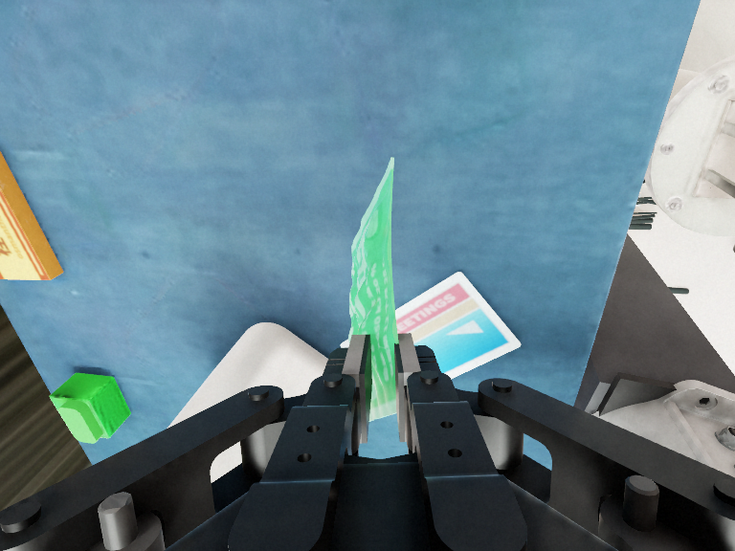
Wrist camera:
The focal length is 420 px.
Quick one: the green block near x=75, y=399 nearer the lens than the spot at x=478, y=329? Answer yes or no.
no
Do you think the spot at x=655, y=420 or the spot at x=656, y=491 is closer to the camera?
the spot at x=656, y=491
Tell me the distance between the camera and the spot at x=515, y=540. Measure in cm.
5.1 cm
